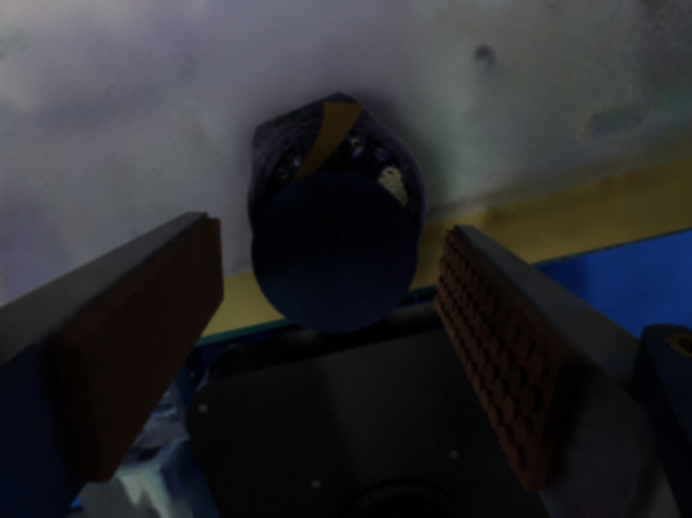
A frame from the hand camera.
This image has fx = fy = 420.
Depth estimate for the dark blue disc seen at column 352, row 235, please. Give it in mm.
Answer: The depth is 106 mm.
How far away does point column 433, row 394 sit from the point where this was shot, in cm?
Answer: Estimated at 55.0 cm.
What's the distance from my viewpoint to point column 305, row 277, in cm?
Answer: It's about 10.9 cm away.
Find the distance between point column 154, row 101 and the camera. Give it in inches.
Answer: About 4.4 in from the camera.
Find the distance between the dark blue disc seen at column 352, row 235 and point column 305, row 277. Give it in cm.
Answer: roughly 1.6 cm
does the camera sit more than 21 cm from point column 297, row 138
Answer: No.
